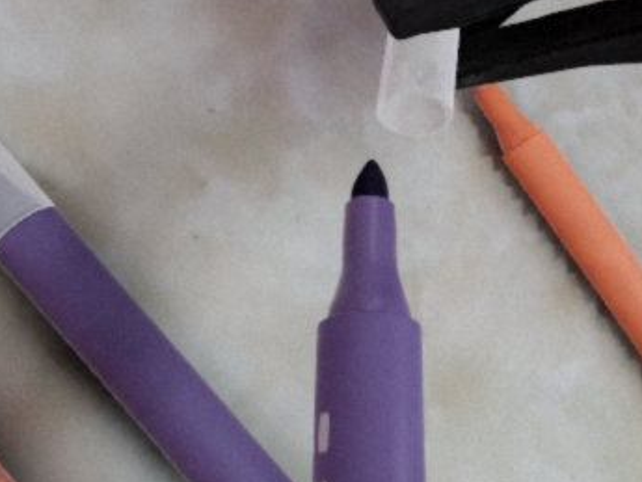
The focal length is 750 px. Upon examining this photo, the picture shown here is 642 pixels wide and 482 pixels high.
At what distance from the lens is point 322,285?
0.185m

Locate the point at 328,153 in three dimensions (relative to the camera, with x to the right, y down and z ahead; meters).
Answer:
(0.002, -0.023, 0.199)

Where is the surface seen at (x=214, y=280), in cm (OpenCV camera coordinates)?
(-2.4, 0.9, 17.3)

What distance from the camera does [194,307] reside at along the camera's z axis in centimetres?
16.9

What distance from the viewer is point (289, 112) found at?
19.8 cm

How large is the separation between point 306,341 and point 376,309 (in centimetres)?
7.8

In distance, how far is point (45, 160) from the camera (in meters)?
0.165

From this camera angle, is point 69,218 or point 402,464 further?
point 69,218

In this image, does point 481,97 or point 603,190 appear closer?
point 481,97

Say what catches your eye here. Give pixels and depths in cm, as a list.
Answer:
- purple pen [153,367]: 14.5 cm

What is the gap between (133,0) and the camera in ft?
0.616

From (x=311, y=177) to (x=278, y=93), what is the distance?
0.080 ft

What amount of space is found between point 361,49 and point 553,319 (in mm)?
96

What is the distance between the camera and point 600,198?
0.793 ft

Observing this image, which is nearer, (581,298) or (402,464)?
(402,464)

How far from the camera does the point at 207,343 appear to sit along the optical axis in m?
0.168

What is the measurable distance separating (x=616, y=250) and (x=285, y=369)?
10.5 centimetres

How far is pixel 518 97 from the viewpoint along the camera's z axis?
240 millimetres
